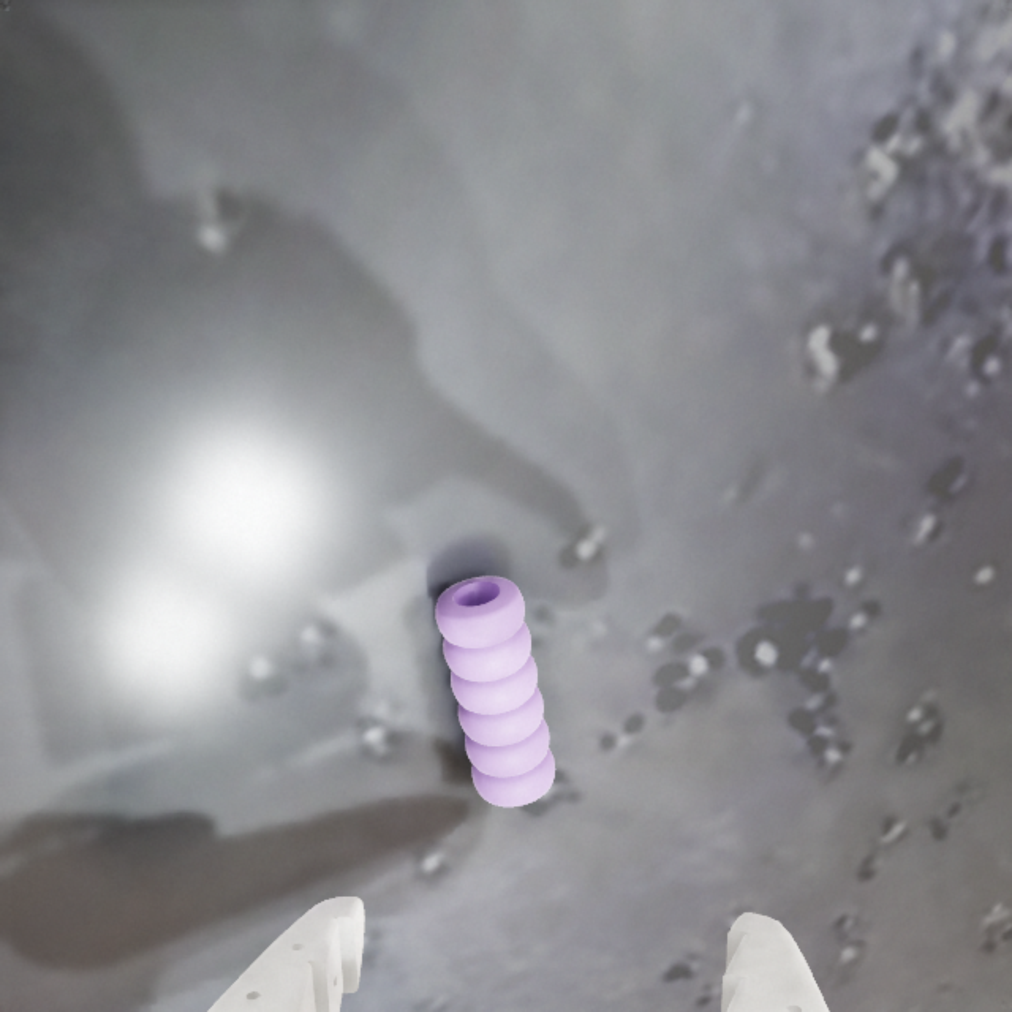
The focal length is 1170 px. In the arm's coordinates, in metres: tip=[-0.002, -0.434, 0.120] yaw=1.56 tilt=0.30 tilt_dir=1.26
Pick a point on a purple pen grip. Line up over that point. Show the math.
Purple pen grip: at (497, 721)
Spot straight below the gripper: (397, 737)
Error right in the image ≈ 0.014 m
Error up in the image ≈ 0.009 m
Image right, in the arm's axes = (cos(yaw), sin(yaw)) = (cos(1.56), sin(1.56)) = (0.011, 1.000)
Image up, in the arm's axes = (-sin(yaw), cos(yaw)) = (-1.000, 0.011)
Move = error right × image right + error up × image up = 0.014 × (0.011, 1.000) + 0.009 × (-1.000, 0.011) = (-0.009, 0.014) m
New position = tip + move = (-0.002, -0.434) + (-0.009, 0.014) = (-0.011, -0.420) m
Distance to move = √((-0.009)² + 0.014²) = 0.017 m
Already lined up (within 0.02 m)? 0.017 < 0.02, so yes
